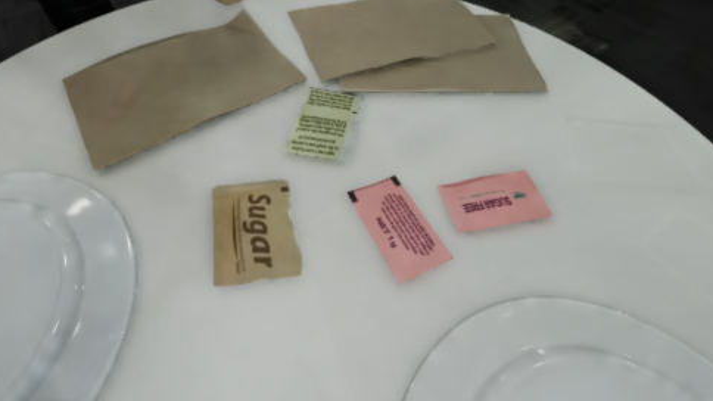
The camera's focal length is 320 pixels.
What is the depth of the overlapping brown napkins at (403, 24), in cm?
31.2
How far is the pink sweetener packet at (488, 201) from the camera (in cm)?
20.6
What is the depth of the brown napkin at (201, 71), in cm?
25.1
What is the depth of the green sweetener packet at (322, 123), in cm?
23.9
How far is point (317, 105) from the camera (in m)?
0.246
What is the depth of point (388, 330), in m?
0.164
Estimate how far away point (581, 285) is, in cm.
17.7
